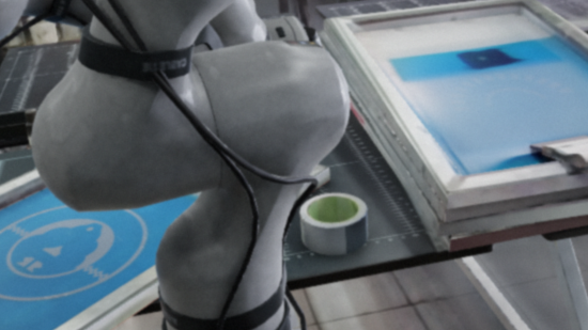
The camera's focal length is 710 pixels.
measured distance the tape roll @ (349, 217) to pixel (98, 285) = 0.385 m
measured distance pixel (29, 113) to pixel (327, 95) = 1.078 m
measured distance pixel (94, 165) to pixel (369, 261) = 0.593 m
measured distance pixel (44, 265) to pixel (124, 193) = 0.614 m
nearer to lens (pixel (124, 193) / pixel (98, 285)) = pixel (124, 193)
